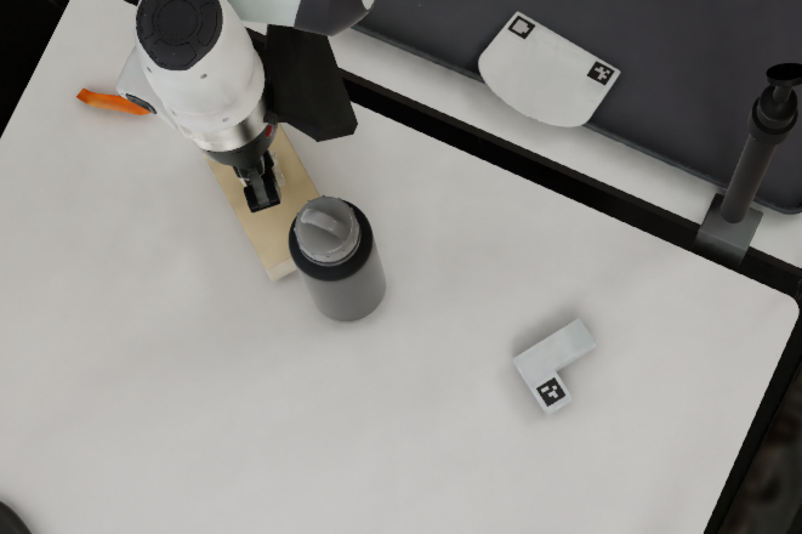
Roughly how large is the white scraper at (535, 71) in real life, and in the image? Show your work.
True size ≈ 11.7 cm
Edge pixels: (490, 44), (596, 107)
Size in pixels = √((596 − 490)² + (107 − 44)²) = 123 px
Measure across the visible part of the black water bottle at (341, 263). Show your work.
True size ≈ 7.1 cm
Edge pixels: (300, 278), (378, 251)
Size in pixels = √((378 − 300)² + (278 − 251)²) = 83 px
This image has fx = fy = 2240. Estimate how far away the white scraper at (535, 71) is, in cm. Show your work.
Distance = focal length × true size ÷ size in pixels = 2240 × 11.7 ÷ 123 = 213.1 cm
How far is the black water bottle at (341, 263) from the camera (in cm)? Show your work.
Distance = focal length × true size ÷ size in pixels = 2240 × 7.1 ÷ 83 = 191.6 cm
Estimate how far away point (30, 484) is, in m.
2.089
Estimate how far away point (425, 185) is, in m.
2.115
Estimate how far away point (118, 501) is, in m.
2.080
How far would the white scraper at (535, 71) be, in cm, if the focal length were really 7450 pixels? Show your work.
Distance = focal length × true size ÷ size in pixels = 7450 × 11.7 ÷ 123 = 708.7 cm
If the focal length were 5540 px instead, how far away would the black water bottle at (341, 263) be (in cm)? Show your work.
Distance = focal length × true size ÷ size in pixels = 5540 × 7.1 ÷ 83 = 473.9 cm
